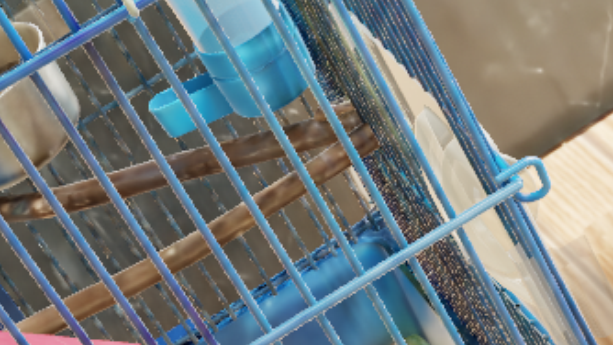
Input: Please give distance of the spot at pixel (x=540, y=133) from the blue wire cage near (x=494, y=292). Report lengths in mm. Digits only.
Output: 730
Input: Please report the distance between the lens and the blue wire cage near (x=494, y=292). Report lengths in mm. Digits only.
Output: 487
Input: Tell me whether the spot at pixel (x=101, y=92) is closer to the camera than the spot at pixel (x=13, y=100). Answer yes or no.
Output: no
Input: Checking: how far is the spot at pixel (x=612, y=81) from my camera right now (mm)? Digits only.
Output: 1209
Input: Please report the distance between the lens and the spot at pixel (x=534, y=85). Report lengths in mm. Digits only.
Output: 1189
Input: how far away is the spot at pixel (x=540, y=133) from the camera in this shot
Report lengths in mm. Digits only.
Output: 1206
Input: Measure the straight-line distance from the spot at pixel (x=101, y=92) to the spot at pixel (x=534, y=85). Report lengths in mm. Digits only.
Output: 304
